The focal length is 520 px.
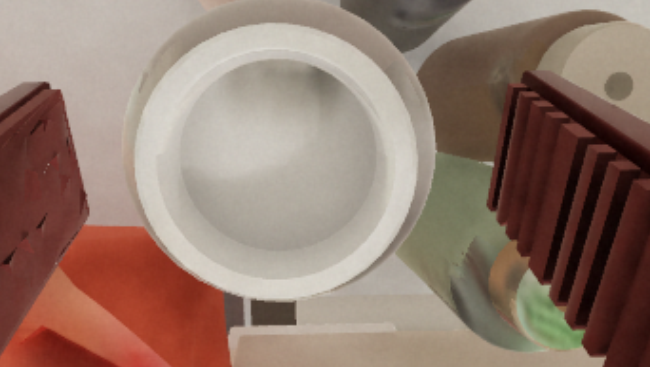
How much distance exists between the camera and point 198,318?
0.139 metres

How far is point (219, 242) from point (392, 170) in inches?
1.27

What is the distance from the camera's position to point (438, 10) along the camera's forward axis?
0.162m

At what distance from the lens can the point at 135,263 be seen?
121mm

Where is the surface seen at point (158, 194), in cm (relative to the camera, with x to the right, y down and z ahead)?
(-2.5, 0.2, 7.7)

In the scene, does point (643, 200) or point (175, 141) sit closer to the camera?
point (643, 200)

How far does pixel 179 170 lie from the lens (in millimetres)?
93

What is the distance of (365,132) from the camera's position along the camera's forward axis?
0.314 ft

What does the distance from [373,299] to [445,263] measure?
4.64 inches

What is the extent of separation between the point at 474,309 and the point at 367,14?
11.2 cm

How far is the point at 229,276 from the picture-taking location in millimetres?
80

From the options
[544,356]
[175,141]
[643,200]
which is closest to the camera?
[643,200]

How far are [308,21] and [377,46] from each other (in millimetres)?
14

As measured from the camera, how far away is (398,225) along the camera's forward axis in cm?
8.1

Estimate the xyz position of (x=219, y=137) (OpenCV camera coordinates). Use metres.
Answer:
(-0.019, -0.008, 0.094)

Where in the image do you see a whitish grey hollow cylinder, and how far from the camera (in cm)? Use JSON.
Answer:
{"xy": [276, 145], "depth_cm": 9.5}

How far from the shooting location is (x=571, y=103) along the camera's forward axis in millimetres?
65
